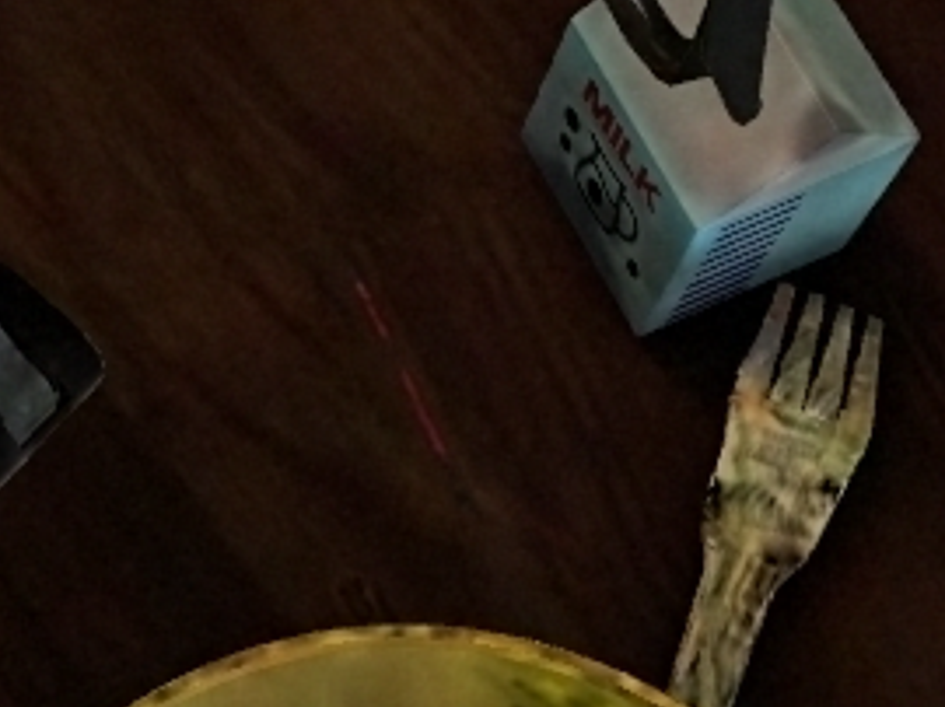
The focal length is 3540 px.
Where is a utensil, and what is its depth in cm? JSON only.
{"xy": [810, 456], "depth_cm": 68.7}
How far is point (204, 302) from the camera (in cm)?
70.8
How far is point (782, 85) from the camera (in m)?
0.656
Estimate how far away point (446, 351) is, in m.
0.709
